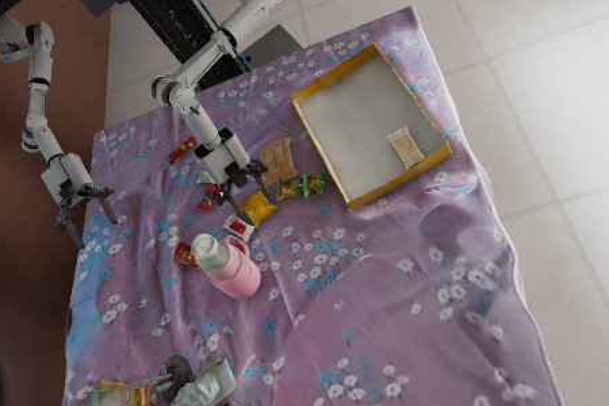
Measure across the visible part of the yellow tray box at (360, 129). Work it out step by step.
Real size ≈ 23.0 cm
Endpoints: (320, 154), (414, 97)
Size in pixels = sqrt((414 - 320)^2 + (154 - 97)^2) = 110 px
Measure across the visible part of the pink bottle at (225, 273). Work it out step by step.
Real size ≈ 8.6 cm
Endpoints: (214, 284), (248, 253)
Size in pixels = sqrt((248 - 214)^2 + (284 - 253)^2) = 46 px
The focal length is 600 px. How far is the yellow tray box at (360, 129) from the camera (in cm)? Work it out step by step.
Depth = focal length * real size / size in pixels = 600 * 23.0 / 110 = 125.5 cm
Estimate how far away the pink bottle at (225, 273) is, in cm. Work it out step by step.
Depth = focal length * real size / size in pixels = 600 * 8.6 / 46 = 112.2 cm
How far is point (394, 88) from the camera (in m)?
1.293
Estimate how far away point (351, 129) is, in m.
1.293
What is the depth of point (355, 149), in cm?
126.4
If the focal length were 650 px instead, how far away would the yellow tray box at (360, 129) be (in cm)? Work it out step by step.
Depth = focal length * real size / size in pixels = 650 * 23.0 / 110 = 135.9 cm
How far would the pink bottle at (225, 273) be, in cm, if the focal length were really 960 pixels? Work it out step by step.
Depth = focal length * real size / size in pixels = 960 * 8.6 / 46 = 179.5 cm
